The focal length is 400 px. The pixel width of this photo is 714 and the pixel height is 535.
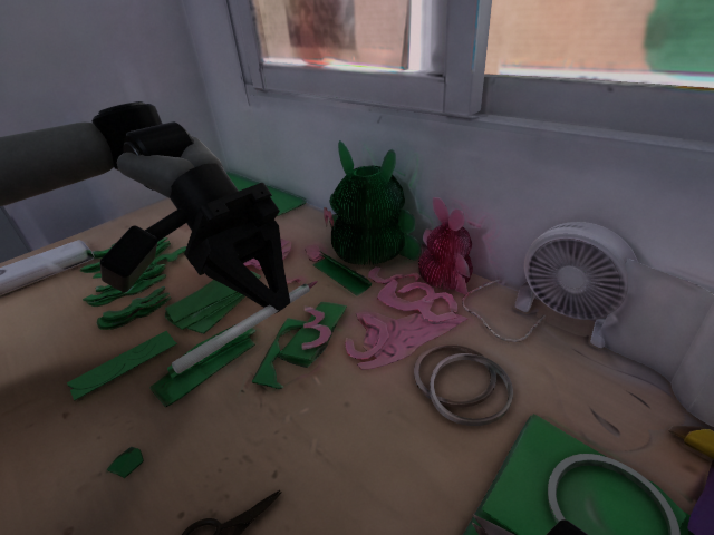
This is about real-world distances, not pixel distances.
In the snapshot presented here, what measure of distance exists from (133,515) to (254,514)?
0.361ft

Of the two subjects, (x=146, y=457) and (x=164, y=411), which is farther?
(x=164, y=411)

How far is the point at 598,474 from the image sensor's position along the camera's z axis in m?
0.34

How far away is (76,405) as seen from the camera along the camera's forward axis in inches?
17.82

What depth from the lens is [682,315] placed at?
386 mm

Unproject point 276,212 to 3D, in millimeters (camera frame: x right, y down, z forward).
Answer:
(-73, -50, 364)

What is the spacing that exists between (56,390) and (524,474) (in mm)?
515

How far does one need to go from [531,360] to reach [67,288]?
0.70 meters

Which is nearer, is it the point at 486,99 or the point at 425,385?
the point at 425,385

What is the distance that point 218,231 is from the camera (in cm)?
38.1

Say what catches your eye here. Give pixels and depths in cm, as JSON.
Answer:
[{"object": "green pleated paper animal", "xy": [376, 229], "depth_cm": 60.9}, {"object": "white power strip", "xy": [64, 262], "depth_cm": 68.9}, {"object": "small white desk fan", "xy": [562, 281], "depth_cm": 46.0}]

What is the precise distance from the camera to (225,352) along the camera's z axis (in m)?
0.50

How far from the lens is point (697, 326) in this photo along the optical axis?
1.221ft

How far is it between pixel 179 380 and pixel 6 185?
10.18 inches

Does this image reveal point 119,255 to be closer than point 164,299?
Yes

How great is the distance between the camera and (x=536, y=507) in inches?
12.52

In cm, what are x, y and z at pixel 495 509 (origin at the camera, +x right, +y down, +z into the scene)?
(11.1, 19.3, 31.9)

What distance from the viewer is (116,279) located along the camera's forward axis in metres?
0.31
